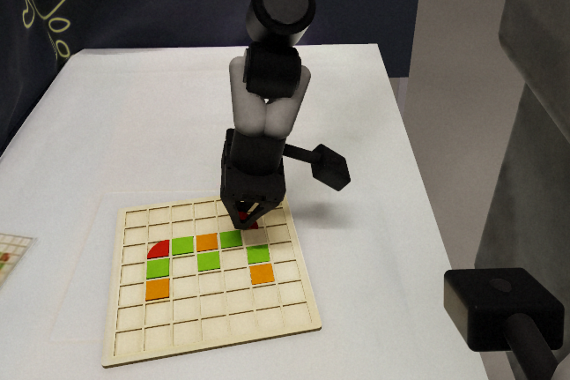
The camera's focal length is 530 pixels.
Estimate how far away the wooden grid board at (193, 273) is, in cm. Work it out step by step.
Real size: about 22.3 cm
Opposite edges: (109, 289), (302, 254)
Size in the image = sqrt((302 - 109)^2 + (289 - 254)^2) = 196 px
Distance from the camera = focal length * real size / size in the image = 530 * 22.3 / 196 = 60.3 cm
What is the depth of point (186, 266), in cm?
61.6
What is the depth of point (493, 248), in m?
0.538
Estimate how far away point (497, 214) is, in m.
0.527
